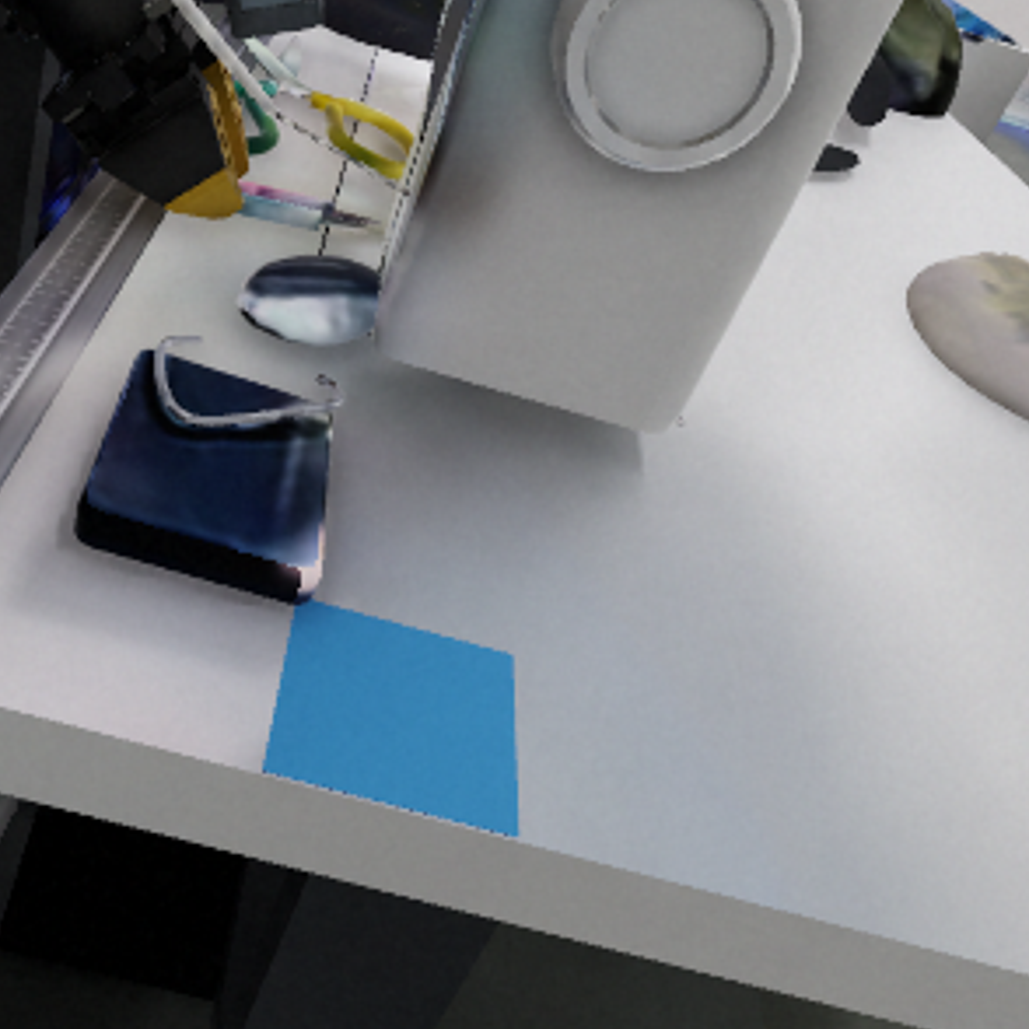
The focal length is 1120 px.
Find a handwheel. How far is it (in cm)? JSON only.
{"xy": [712, 26], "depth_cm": 35.1}
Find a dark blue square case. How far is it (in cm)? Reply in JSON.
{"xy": [260, 509], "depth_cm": 36.2}
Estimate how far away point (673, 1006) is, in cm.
109.7
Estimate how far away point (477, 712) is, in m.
0.334
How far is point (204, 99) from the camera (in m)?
0.501
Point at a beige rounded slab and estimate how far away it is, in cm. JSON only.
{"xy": [964, 313], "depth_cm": 66.8}
